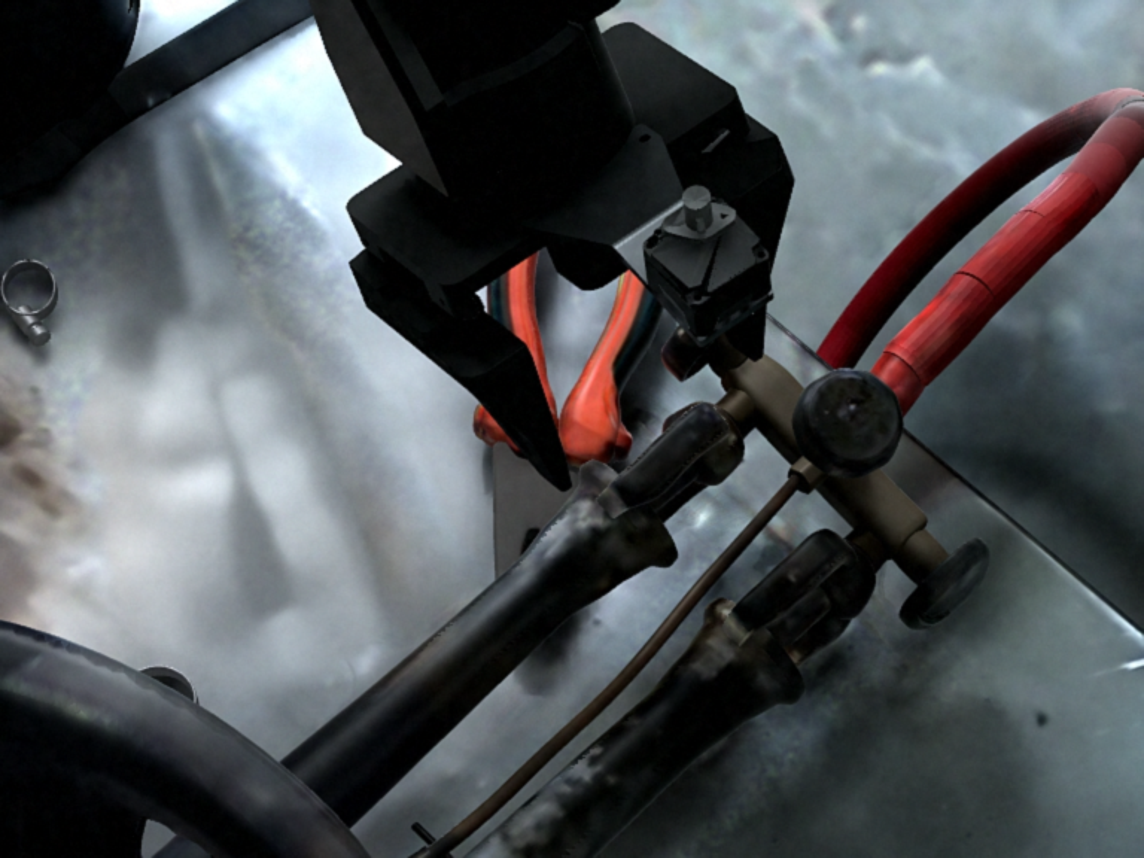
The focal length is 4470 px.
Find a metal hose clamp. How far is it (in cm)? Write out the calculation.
Pixel: (23, 319)
Opposite edges: (12, 316), (56, 284)
Apparent size = √((56 - 12)² + (316 - 284)²) = 54 px
Physical size ≈ 1.8 cm
Distance from the camera = focal length × physical size / apparent size = 4470 × 1.8 / 54 = 149.0 cm
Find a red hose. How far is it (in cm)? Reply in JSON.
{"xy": [1091, 179], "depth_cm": 146.1}
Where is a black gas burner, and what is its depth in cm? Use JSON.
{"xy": [84, 782], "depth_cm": 128.5}
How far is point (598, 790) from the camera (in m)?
1.34
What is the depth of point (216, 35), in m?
1.50
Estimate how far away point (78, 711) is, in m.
1.25
